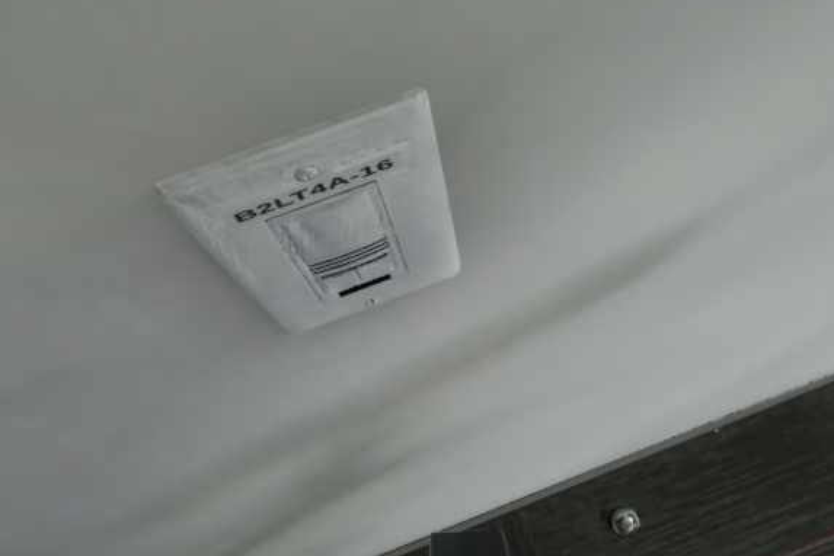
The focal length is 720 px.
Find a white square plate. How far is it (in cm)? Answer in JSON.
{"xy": [246, 205], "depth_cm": 19.9}
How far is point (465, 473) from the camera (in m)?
0.741
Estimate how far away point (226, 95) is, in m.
0.169
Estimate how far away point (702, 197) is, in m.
0.326
